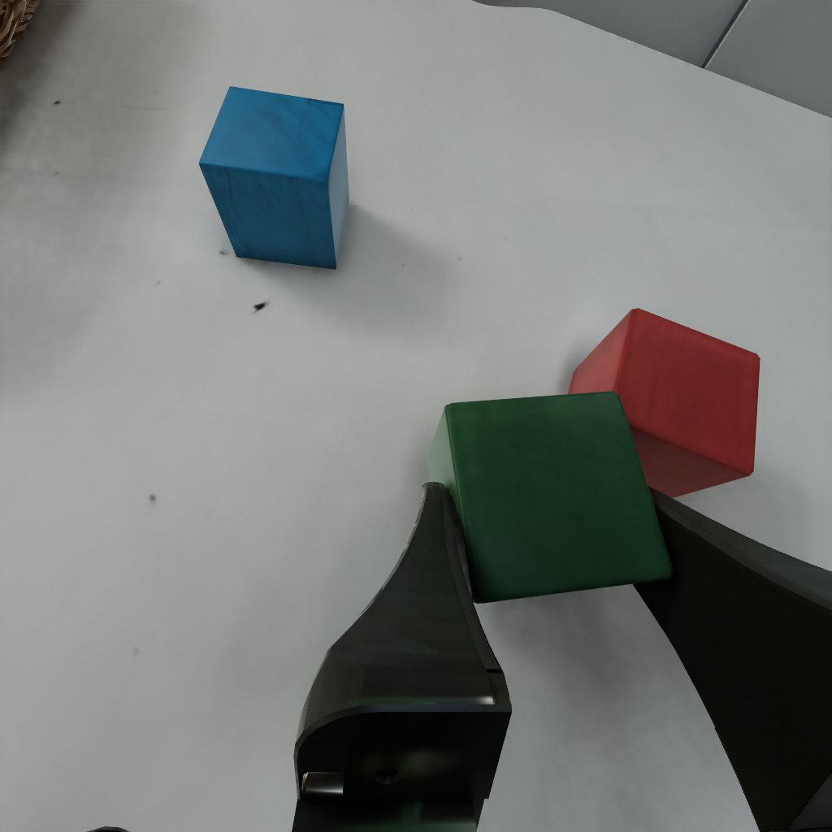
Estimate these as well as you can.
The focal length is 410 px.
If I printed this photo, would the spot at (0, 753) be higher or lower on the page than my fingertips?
The spot at (0, 753) is lower in the photo.
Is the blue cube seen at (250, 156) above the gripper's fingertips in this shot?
Yes.
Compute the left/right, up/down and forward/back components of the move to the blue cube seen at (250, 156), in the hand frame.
That's 93 mm to the left, 103 mm up and 93 mm forward.
